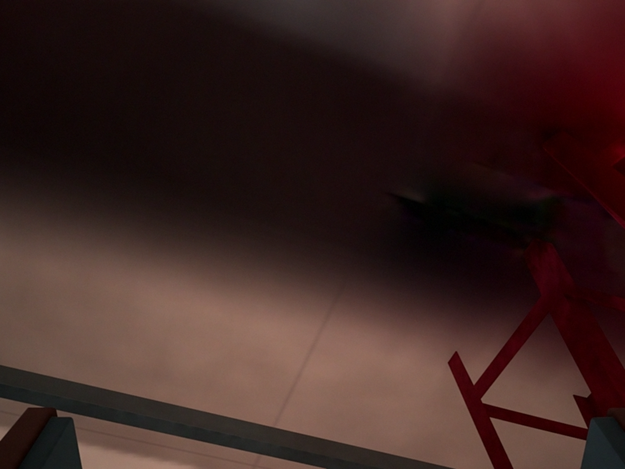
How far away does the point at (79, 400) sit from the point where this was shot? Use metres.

1.045 m.

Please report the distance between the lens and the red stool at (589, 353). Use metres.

0.888 m.

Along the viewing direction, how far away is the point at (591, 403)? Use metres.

1.311 m.

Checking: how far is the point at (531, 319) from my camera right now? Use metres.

1.037 m.

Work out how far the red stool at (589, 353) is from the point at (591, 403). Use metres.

0.513 m.

